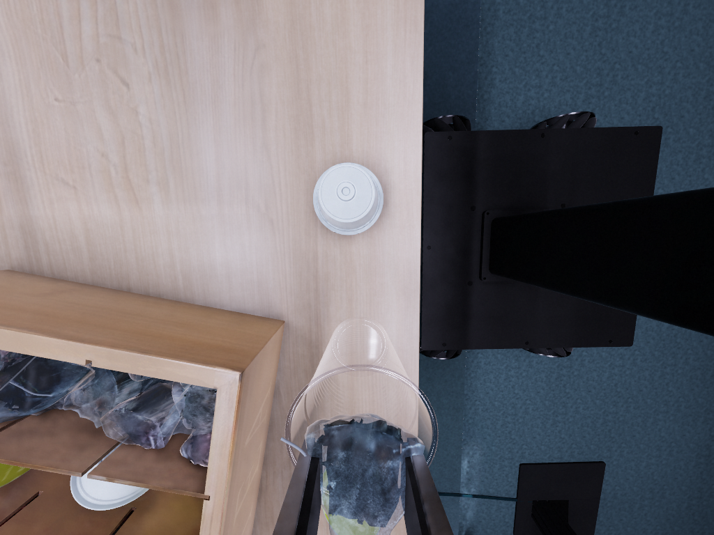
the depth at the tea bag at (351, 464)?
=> The depth is 88 mm.
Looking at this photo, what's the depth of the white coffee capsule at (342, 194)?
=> 147 mm from the camera.
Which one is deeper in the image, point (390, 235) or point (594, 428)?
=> Point (594, 428), it's more distant.
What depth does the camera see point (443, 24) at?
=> Depth: 757 mm.
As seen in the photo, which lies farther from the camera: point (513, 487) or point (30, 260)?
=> Point (513, 487) is further away.
